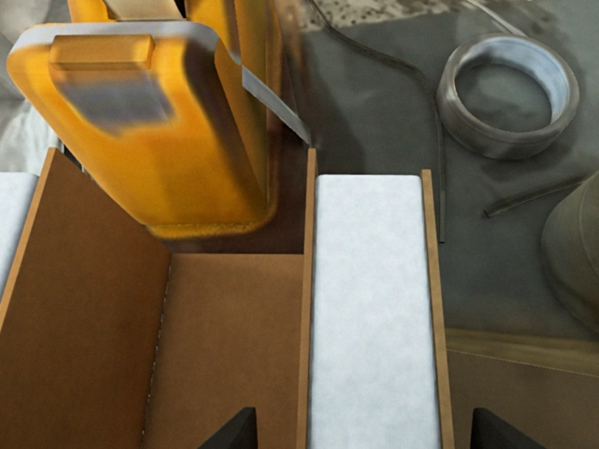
The hand-frame displacement from the fingertips to the clear tape roll at (532, 54) is 13.3 cm right, 11.1 cm up and 23.5 cm forward.
The forward distance from the fingertips along the gripper's pointing direction to the long narrow strip at (443, 228) is 17.1 cm.
Point (391, 94) sits 25.3 cm from the gripper's fingertips.
The off-center distance of the long narrow strip at (443, 228) from the gripper centerline is 6.0 cm right.
For a straight-on approach to point (474, 127), shift the end effector 8.2 cm right and 6.2 cm up.
